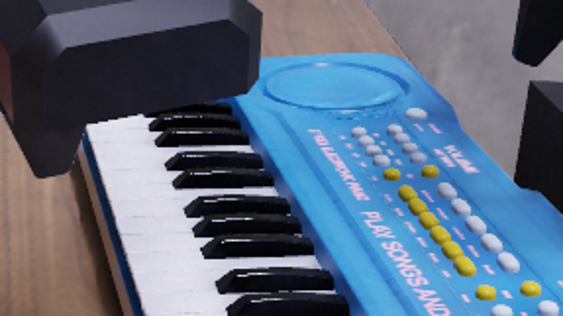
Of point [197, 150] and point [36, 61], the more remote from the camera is point [197, 150].
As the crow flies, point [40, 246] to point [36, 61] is 28.3 cm.
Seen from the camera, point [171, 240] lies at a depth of 55.8 cm.
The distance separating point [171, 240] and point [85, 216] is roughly 10.2 cm.
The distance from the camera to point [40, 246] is 61.7 cm.
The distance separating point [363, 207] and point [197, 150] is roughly 10.5 cm.
